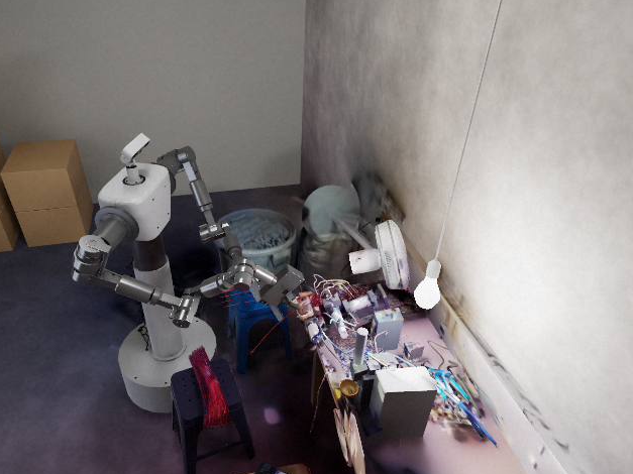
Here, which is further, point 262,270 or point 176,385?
point 176,385

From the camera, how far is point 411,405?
5.238ft

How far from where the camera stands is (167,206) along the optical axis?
6.869 feet

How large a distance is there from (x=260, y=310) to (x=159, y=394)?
26.05 inches

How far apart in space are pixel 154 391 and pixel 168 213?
943 millimetres

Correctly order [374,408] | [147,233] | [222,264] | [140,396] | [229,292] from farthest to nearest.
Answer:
[222,264] → [229,292] → [140,396] → [147,233] → [374,408]

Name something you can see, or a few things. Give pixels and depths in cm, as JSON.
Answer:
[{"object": "pale round disc", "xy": [328, 205], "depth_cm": 298.9}, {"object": "tan wooden board", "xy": [292, 472], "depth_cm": 187.4}, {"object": "rectangular box", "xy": [401, 396], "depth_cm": 156.1}, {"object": "grey box", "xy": [394, 324], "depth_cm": 194.0}]

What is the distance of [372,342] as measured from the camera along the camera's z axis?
2.02m

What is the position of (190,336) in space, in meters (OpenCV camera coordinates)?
(-0.702, 0.553, 2.655)

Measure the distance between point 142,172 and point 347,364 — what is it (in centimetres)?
117.6

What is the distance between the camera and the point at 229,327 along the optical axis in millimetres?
2873

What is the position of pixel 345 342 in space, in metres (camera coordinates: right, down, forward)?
(0.125, 0.452, 2.042)

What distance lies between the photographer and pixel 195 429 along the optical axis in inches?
82.73

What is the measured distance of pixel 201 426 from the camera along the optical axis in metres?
2.11

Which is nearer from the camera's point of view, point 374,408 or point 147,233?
point 374,408

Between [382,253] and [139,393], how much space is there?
4.728 ft

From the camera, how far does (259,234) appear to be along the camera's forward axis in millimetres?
3101

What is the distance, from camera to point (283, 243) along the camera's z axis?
303.7 centimetres
